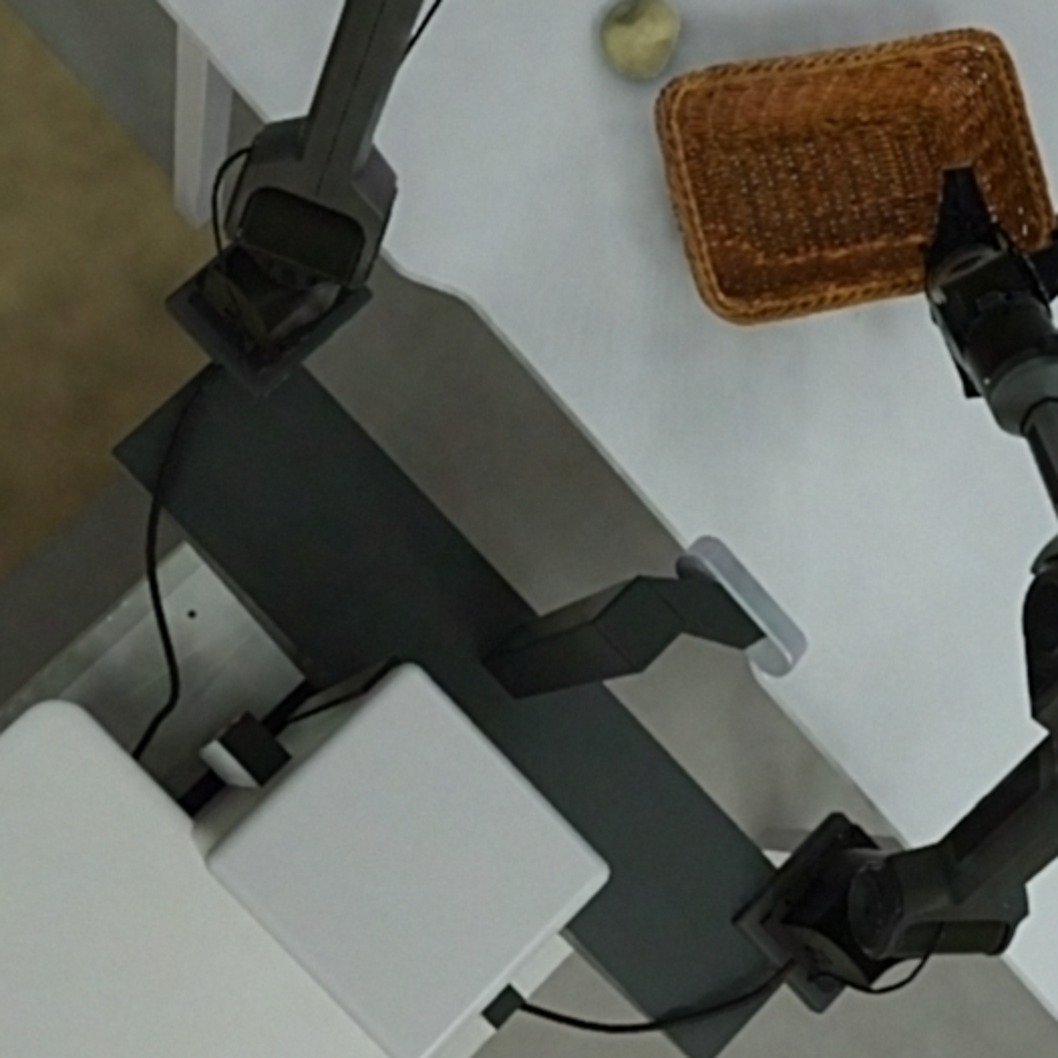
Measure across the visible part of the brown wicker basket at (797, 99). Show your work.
Physical size ~ 19.2 cm
Edge pixels: (831, 48), (880, 299)
Size in pixels = sqrt((880 - 831)**2 + (299 - 48)**2) = 256 px
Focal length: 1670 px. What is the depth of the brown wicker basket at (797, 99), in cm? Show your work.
Depth = focal length * physical size / size in pixels = 1670 * 19.2 / 256 = 125.2 cm
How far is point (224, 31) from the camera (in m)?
1.26
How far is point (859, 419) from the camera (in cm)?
132.7
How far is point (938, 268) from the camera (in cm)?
115.7
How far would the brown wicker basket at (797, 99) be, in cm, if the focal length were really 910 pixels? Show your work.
Depth = focal length * physical size / size in pixels = 910 * 19.2 / 256 = 68.2 cm
